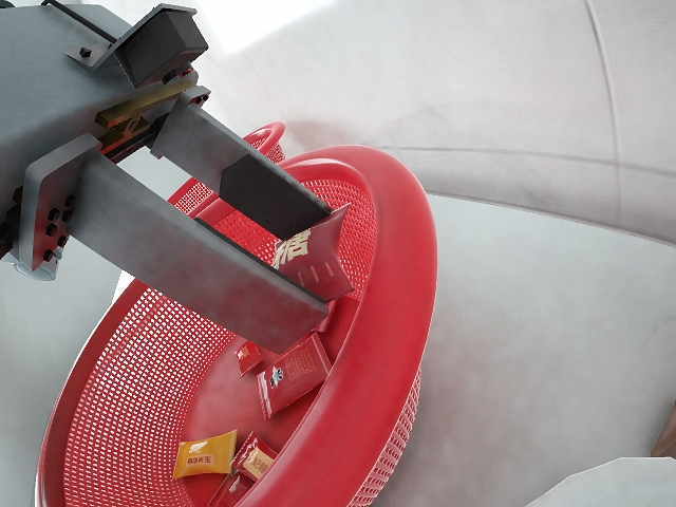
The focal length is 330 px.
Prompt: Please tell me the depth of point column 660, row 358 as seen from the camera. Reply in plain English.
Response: 114 millimetres from the camera.

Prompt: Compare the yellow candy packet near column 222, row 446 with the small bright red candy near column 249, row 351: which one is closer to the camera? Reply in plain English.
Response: Should be the yellow candy packet.

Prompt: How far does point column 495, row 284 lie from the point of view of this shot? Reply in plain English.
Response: Looks like 223 millimetres.

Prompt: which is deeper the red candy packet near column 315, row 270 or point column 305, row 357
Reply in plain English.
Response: Point column 305, row 357 is the farther one.

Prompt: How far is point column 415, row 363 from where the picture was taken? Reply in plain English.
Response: The camera is 80 millimetres from point column 415, row 363.

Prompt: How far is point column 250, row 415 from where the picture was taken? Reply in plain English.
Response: It's roughly 247 millimetres from the lens.

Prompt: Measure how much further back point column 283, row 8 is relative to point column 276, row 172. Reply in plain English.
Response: by 168 millimetres

